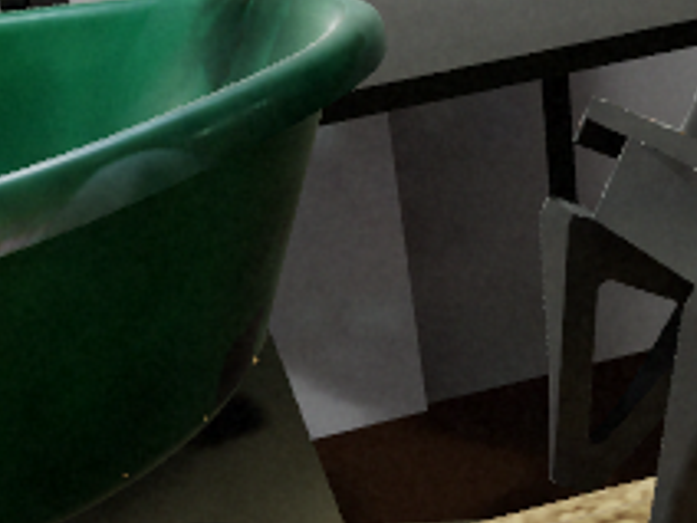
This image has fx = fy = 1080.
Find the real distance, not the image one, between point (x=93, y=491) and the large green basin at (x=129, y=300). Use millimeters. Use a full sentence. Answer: Taking depth into account, point (x=93, y=491) and the large green basin at (x=129, y=300) are 91 mm apart.
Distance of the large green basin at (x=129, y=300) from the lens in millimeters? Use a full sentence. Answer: Seen from the camera, the large green basin at (x=129, y=300) lies at a depth of 381 mm.
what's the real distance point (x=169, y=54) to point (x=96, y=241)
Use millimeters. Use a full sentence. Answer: Measured in 3D, the distance from point (x=169, y=54) to point (x=96, y=241) is 349 mm.
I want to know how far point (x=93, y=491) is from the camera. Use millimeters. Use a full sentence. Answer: The depth of point (x=93, y=491) is 424 mm.
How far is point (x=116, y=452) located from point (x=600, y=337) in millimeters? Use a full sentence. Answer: The estimated distance from point (x=600, y=337) to point (x=116, y=452) is 1529 mm.
